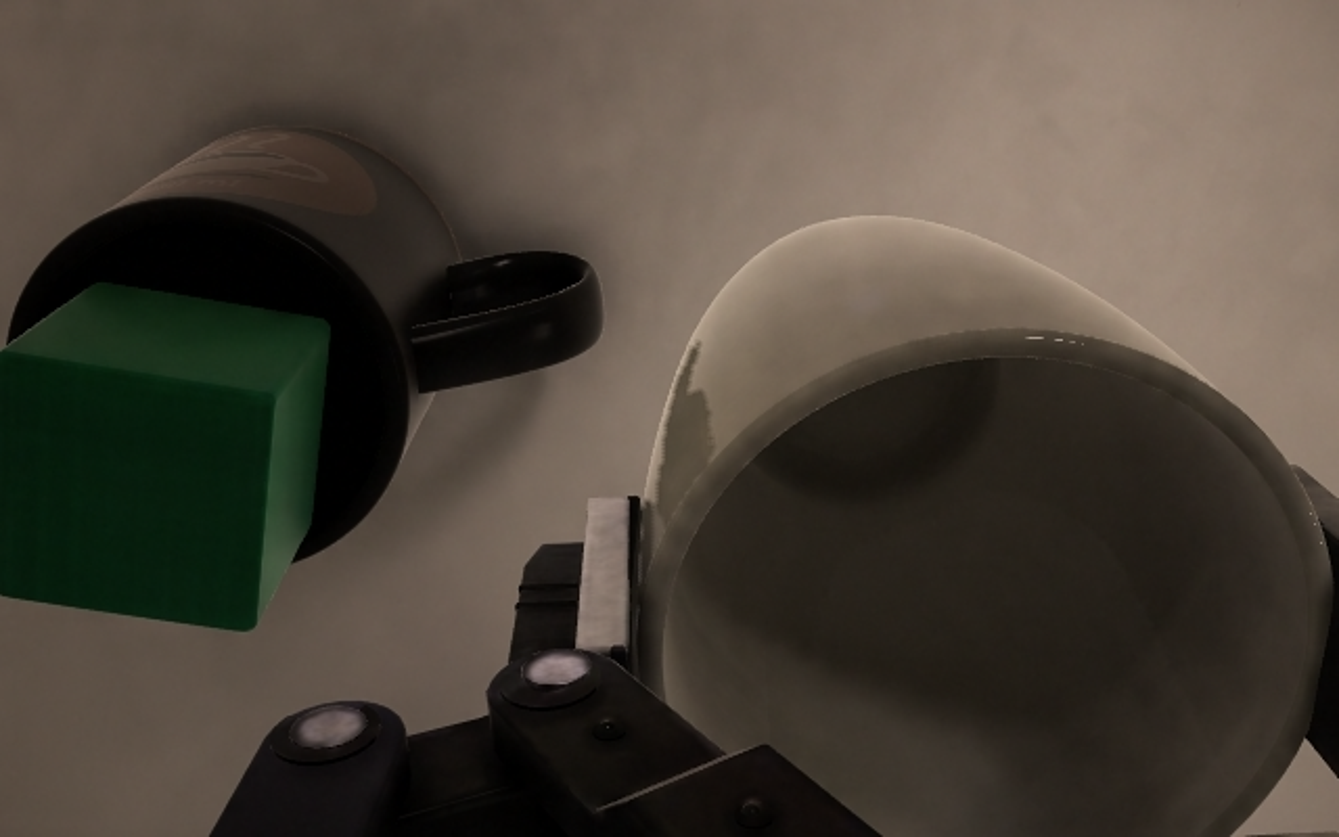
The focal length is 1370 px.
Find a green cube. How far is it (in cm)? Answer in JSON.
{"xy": [101, 415], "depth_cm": 24.5}
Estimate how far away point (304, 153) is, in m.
0.335
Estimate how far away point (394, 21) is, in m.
0.357
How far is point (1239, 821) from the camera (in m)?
0.146
